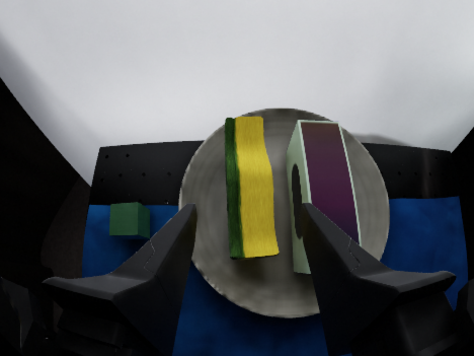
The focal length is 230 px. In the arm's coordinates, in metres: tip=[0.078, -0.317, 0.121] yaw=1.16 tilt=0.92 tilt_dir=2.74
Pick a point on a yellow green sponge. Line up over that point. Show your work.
Yellow green sponge: at (247, 166)
Where the gripper would land: (247, 221)
Error right in the picture ≈ -0.001 m
Error up in the picture ≈ 0.035 m
Picture right, in the arm's axes = (cos(yaw), sin(yaw)) = (cos(1.16), sin(1.16)) = (0.399, 0.917)
Picture up, in the arm's axes = (-sin(yaw), cos(yaw)) = (-0.917, 0.399)
Move = error right × picture right + error up × picture up = -0.001 × (0.399, 0.917) + 0.035 × (-0.917, 0.399) = (-0.032, 0.013) m
Target = tip + move = (0.078, -0.317) + (-0.032, 0.013) = (0.046, -0.304) m
Distance to move = √((-0.032)² + 0.013²) = 0.035 m
Lined up already (within 0.02 m)? 0.035 ≥ 0.02, so no
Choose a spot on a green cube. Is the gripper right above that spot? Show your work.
Green cube: at (124, 226)
Where the gripper would land: (247, 221)
Error right in the picture ≈ -0.109 m
Error up in the picture ≈ -0.001 m
Picture right, in the arm's axes = (cos(yaw), sin(yaw)) = (cos(1.16), sin(1.16)) = (0.399, 0.917)
Picture up, in the arm's axes = (-sin(yaw), cos(yaw)) = (-0.917, 0.399)
Move = error right × picture right + error up × picture up = -0.109 × (0.399, 0.917) + (-0.001) × (-0.917, 0.399) = (-0.043, -0.100) m
Target = tip + move = (0.078, -0.317) + (-0.043, -0.100) = (0.035, -0.417) m
Distance to move = √((-0.043)² + (-0.100)²) = 0.109 m
Lined up (within 0.02 m)? 0.109 ≥ 0.02, so no
